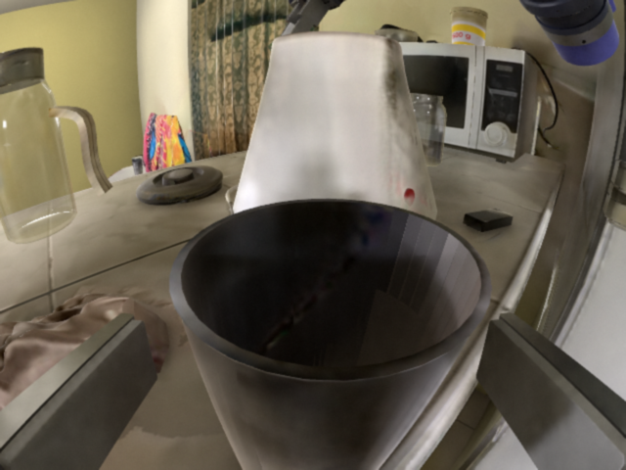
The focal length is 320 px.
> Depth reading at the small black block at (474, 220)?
31.9 centimeters
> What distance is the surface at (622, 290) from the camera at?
26.9 centimeters
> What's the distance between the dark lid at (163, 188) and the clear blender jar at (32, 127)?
19.4 centimeters
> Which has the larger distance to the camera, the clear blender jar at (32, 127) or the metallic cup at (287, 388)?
the clear blender jar
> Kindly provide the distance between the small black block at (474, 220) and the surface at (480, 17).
68.0 centimeters
